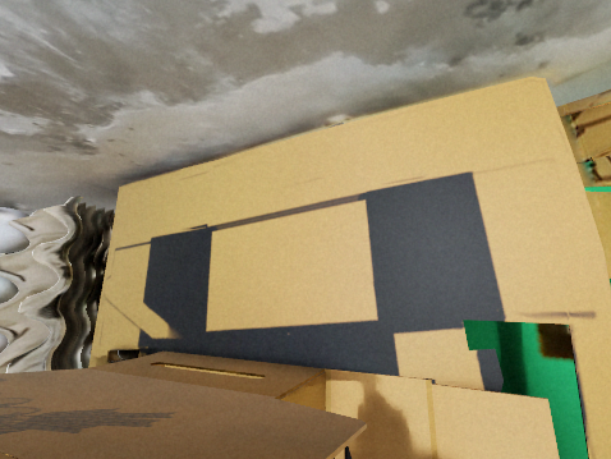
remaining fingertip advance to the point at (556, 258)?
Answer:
approximately 6.6 centimetres
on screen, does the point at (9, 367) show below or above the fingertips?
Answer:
above
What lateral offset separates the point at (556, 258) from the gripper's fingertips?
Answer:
right by 12.2 centimetres
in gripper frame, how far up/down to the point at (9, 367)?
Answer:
down by 7.6 centimetres
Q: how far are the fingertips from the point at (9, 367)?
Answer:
approximately 30.1 centimetres
